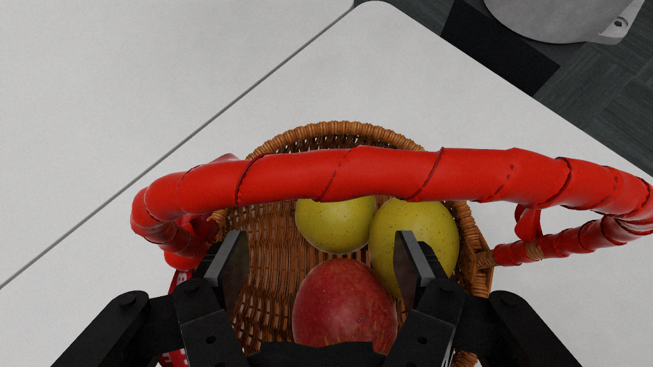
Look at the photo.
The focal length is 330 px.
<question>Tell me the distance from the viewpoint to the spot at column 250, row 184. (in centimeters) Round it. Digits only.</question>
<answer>6</answer>
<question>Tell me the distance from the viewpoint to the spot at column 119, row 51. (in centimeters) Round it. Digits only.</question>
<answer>35</answer>
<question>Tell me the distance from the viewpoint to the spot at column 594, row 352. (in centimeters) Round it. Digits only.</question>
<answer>24</answer>
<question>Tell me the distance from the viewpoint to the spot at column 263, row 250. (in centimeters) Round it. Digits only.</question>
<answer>24</answer>
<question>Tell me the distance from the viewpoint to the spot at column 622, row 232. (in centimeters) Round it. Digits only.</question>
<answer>10</answer>
